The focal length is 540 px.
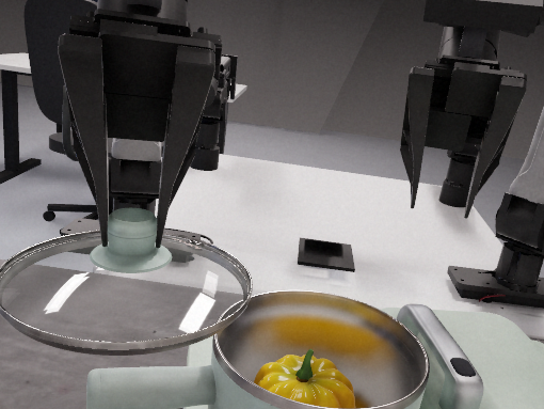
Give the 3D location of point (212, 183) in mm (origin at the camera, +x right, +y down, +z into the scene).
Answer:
(-130, -46, 1196)

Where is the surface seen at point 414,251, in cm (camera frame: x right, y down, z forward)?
(25.8, 8.5, 96.5)

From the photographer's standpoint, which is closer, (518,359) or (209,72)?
(209,72)

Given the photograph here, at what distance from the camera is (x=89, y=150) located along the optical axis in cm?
31.3

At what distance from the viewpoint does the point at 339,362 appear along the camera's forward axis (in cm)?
47.2

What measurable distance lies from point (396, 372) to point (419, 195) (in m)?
0.92

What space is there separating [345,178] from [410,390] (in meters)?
0.98

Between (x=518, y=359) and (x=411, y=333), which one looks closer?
(x=411, y=333)

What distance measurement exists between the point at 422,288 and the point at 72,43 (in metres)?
0.68

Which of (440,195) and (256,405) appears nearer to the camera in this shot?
(256,405)

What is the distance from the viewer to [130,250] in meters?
0.33

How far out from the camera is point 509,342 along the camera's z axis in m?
0.53

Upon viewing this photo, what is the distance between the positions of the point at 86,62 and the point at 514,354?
0.45m

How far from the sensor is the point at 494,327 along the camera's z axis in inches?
21.86

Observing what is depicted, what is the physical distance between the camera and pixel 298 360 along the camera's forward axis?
42.4 cm

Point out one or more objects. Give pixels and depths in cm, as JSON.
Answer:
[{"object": "clear lid", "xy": [58, 290], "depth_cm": 30.5}]

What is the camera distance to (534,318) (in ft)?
2.55

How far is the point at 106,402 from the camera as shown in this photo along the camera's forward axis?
348mm
